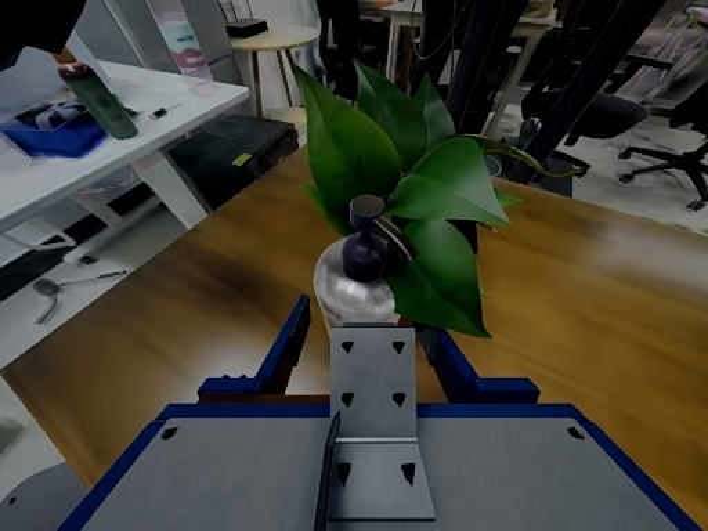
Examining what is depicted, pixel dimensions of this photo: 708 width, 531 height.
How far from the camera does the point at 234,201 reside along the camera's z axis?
1.222 ft

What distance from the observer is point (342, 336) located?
0.069 m

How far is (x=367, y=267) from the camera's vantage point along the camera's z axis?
130 millimetres

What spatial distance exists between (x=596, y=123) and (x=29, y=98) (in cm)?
219.3

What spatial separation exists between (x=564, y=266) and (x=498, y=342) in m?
0.165

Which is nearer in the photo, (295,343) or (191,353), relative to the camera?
(295,343)

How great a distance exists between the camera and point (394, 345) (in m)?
0.068

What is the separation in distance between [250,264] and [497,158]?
777mm

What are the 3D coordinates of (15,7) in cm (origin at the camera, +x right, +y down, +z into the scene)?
(-13.3, -10.2, 8.5)

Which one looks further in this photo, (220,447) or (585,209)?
(585,209)

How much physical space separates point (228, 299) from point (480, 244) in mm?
353

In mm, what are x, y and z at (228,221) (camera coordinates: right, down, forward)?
(-199, -69, 344)

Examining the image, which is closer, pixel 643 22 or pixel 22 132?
pixel 643 22

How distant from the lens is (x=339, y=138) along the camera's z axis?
12.0cm

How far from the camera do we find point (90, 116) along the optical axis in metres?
0.433

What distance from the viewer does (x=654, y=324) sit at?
0.252 m

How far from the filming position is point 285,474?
0.200 ft
